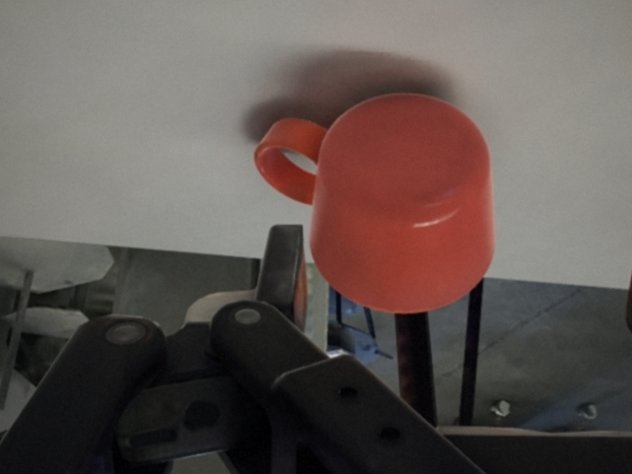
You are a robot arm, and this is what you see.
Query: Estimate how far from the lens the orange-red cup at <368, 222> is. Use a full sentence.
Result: Looking through the camera, the orange-red cup at <368, 222> is about 20.1cm away.
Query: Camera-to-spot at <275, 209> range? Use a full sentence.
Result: The spot at <275, 209> lies at roughly 28.9cm from the camera.
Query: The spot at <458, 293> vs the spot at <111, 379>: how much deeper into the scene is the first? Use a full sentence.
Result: Along the optical axis, the spot at <458, 293> is offset behind the spot at <111, 379> by 11.8cm.
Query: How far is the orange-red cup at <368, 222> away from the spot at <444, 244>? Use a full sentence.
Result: The estimated distance from the spot at <444, 244> to the orange-red cup at <368, 222> is 2.2cm.
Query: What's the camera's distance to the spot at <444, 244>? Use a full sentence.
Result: From the viewpoint of this photo, the spot at <444, 244> is 20.5cm away.
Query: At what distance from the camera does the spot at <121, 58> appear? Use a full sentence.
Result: Judging by eye, the spot at <121, 58> is 21.1cm from the camera.
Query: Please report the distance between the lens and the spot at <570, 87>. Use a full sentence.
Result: Measured from the camera, the spot at <570, 87> is 21.9cm away.
